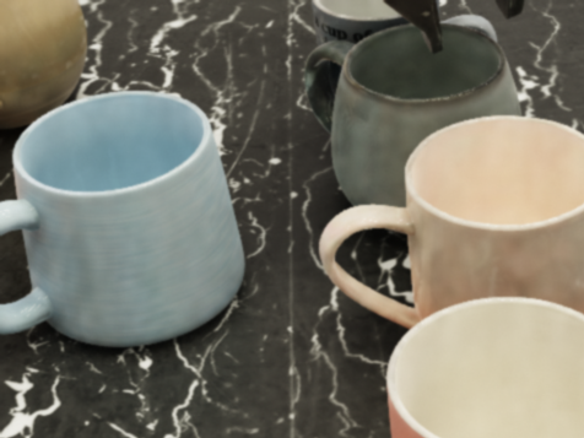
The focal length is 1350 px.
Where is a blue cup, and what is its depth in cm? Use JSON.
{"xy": [150, 189], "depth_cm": 59.0}
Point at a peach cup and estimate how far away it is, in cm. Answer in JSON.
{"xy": [540, 232], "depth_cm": 54.8}
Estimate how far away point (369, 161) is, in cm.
65.1
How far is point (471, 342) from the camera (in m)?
0.495
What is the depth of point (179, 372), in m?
0.619
